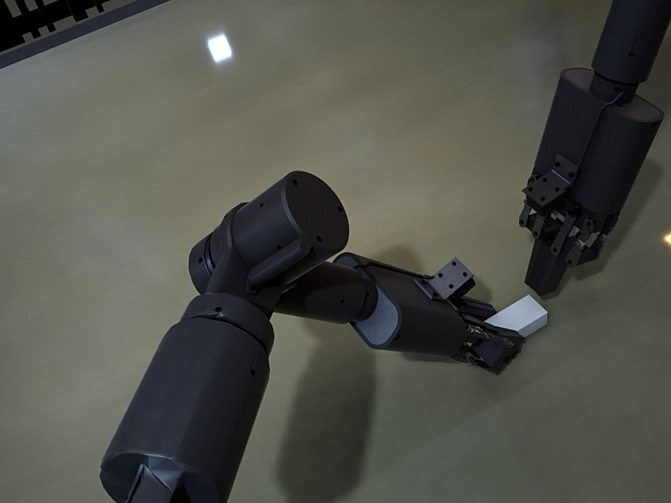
### How far is the spot at (x=38, y=190) from where the picture was taken?
109.9 cm

### Depth to the spot at (x=450, y=438), please.
74.7 cm

### What's the straight distance from the spot at (x=243, y=179) over to the spot at (x=450, y=438)?
46.6 cm

### need distance the spot at (x=573, y=192) to the spot at (x=316, y=278)
26.2 cm

### For my depth test, please say which of the spot at (x=316, y=278) and the spot at (x=573, y=192) is the farther object.
the spot at (x=573, y=192)

